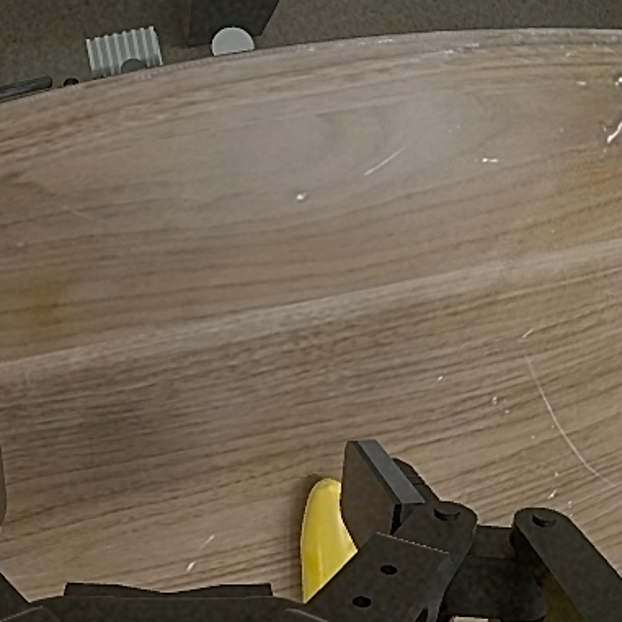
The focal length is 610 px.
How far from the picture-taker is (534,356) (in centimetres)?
29.2

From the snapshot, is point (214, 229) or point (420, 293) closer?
point (214, 229)

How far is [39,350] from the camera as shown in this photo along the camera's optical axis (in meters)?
0.24

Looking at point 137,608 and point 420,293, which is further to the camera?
point 420,293

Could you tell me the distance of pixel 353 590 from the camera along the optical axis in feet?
0.24

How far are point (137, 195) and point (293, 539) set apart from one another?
17.4cm

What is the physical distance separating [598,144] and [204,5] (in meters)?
0.71

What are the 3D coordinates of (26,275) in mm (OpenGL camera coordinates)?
(-117, 16, -233)

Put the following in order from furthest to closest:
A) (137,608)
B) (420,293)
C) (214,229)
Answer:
(420,293) → (214,229) → (137,608)

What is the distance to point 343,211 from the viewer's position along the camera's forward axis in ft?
0.85

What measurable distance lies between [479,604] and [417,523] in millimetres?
22

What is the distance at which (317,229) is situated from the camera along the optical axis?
257mm

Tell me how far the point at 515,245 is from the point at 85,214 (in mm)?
194

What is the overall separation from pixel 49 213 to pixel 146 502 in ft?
0.44

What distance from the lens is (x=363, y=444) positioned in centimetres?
14.3

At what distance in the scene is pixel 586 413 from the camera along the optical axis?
0.31 metres

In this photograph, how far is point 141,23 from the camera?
100.7cm

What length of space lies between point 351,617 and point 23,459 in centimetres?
22.2

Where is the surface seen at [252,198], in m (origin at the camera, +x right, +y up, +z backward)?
(-0.024, 0.047, -0.249)

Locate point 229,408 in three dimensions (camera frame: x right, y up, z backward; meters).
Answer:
(-0.035, -0.043, -0.261)

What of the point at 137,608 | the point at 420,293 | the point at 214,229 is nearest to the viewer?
the point at 137,608

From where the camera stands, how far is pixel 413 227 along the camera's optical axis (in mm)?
267

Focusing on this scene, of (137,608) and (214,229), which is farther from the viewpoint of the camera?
(214,229)
